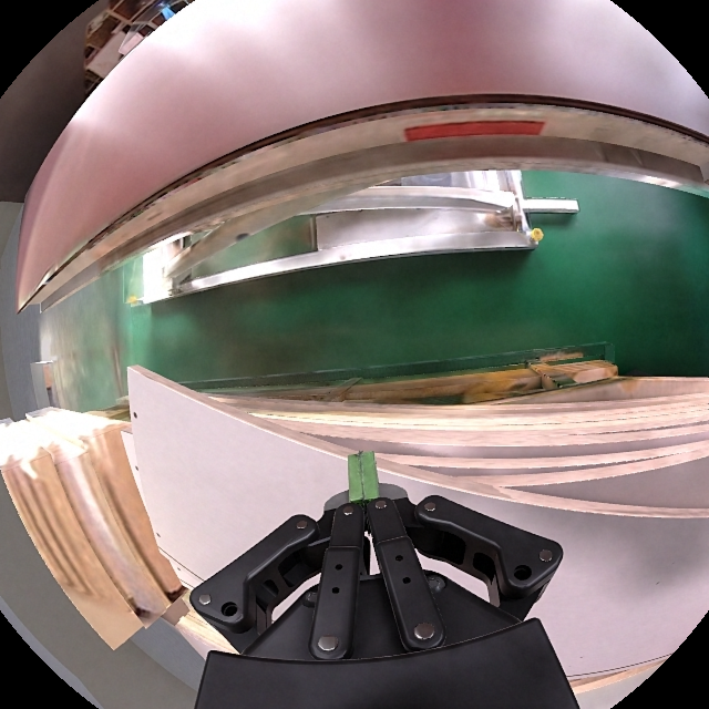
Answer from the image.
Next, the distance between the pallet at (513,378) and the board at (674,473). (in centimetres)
58.1 cm
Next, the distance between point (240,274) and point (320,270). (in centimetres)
36.2 cm
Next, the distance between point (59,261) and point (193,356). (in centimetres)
104.0 cm
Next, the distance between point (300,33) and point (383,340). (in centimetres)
100.6 cm
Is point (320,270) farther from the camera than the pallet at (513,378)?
yes
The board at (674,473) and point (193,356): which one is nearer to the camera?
the board at (674,473)
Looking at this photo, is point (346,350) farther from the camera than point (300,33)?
yes
